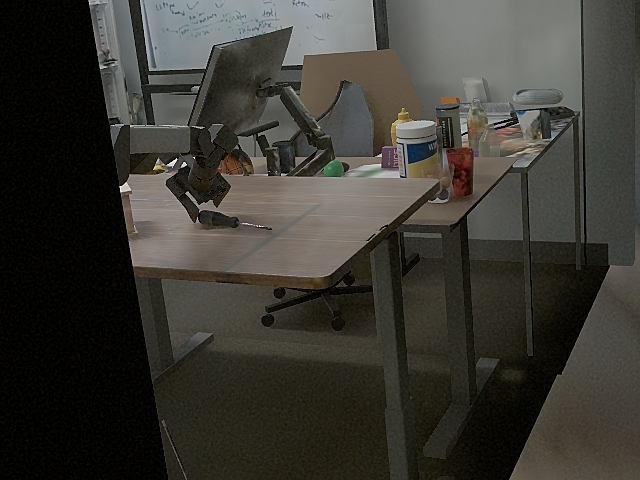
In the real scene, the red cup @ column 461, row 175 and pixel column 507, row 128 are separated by 3.8 feet, point to point.
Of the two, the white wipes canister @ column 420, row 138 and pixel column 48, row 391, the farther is the white wipes canister @ column 420, row 138.
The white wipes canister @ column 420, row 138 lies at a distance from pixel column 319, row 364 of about 3.7 feet.
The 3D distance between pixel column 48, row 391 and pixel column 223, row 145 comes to 4.5 feet.
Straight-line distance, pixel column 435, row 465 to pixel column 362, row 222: 3.2 feet.
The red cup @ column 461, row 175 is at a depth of 9.0 feet.
